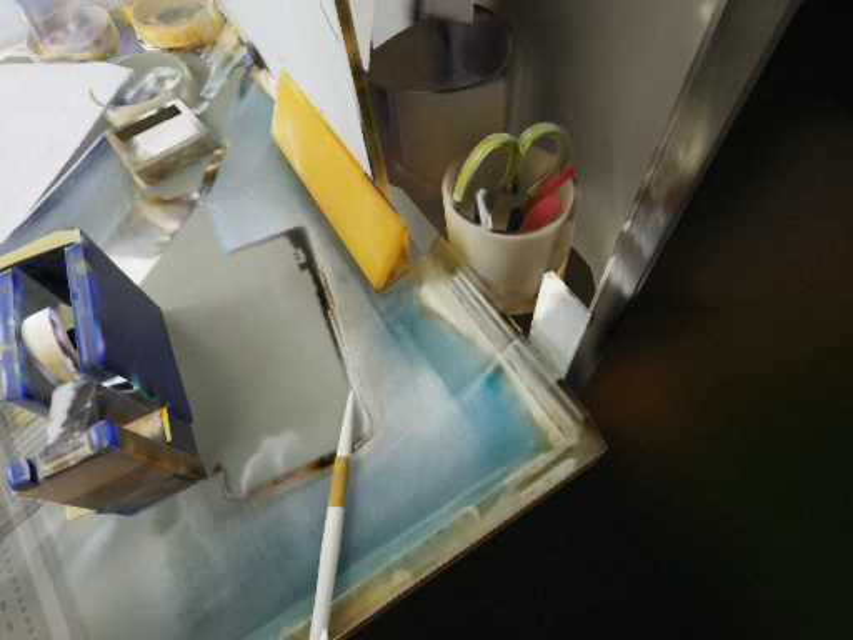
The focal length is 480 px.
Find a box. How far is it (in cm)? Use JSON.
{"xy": [102, 439], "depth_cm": 19.0}
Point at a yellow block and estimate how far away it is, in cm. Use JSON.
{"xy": [329, 167], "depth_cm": 33.0}
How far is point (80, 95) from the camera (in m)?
0.41
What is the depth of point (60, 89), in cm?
42.0
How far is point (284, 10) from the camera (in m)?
0.28
